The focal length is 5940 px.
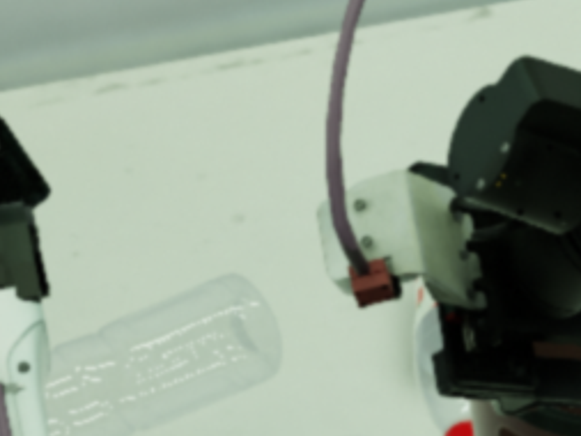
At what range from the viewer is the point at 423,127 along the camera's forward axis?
3.575 m

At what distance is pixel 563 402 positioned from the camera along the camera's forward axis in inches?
114.37

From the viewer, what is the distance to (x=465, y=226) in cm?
283.4

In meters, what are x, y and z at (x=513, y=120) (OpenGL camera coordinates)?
(0.102, 0.045, -2.727)

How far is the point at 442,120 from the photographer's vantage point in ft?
11.743

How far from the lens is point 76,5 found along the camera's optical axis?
3.624 metres

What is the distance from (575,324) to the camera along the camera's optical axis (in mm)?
2846

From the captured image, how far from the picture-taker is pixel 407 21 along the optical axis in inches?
144.03

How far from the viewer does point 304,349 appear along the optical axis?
3.419 m

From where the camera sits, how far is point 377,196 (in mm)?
2802
